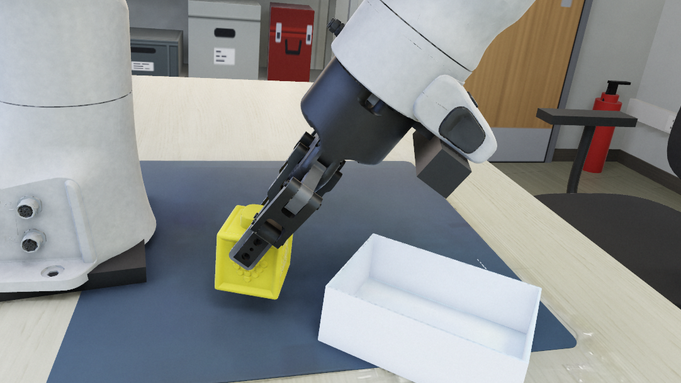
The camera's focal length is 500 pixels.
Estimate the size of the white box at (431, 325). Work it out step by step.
Real span: about 15.9 cm
Edges: (324, 290), (529, 357)
Span in pixels = sqrt((529 - 324)^2 + (357 - 290)^2) = 216 px
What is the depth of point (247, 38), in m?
1.99
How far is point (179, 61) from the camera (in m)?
1.99
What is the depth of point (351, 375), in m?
0.36
